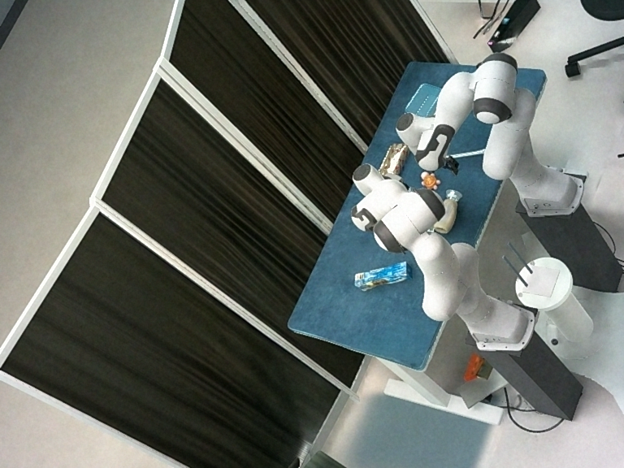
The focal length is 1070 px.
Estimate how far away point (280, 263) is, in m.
4.03
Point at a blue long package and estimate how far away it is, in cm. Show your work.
Position in the image: (401, 269)
Edge pixels: (355, 283), (411, 269)
Apparent size = sqrt((411 - 355)^2 + (283 - 269)^2) = 58 px
Actual size: about 21.1 cm
Distance = focal length * actual size / apparent size = 1070 * 21.1 / 58 = 389.3 cm
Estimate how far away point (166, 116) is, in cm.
346.2
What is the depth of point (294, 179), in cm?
404.2
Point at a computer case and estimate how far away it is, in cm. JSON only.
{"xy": [522, 11], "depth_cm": 498.2}
